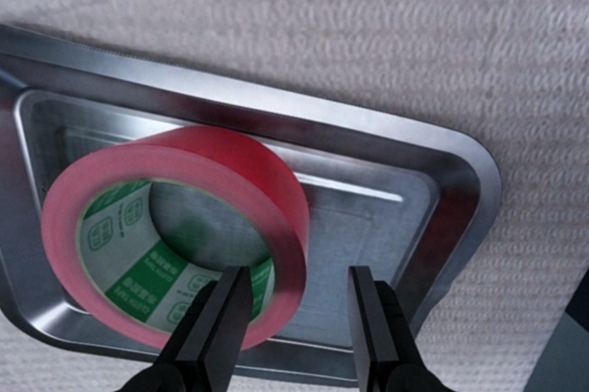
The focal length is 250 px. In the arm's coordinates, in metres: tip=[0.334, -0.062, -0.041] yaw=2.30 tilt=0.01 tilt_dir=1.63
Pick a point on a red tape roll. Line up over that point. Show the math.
Red tape roll: at (113, 283)
Spot straight below the gripper: (300, 275)
Offset right in the image ≈ -0.083 m
Offset up in the image ≈ -0.010 m
Image right, in the arm's axes = (cos(yaw), sin(yaw)) = (cos(2.30), sin(2.30)) = (-0.666, 0.746)
Image up, in the arm's axes = (-sin(yaw), cos(yaw)) = (-0.746, -0.666)
Move = offset right × image right + offset up × image up = -0.083 × (-0.666, 0.746) + (-0.010) × (-0.746, -0.666) = (0.063, -0.055) m
New position = tip + move = (0.334, -0.062) + (0.063, -0.055) = (0.397, -0.117) m
Length of the move = √(0.063² + (-0.055)²) = 0.084 m
Already lined up (within 0.02 m)? 0.084 ≥ 0.02, so no
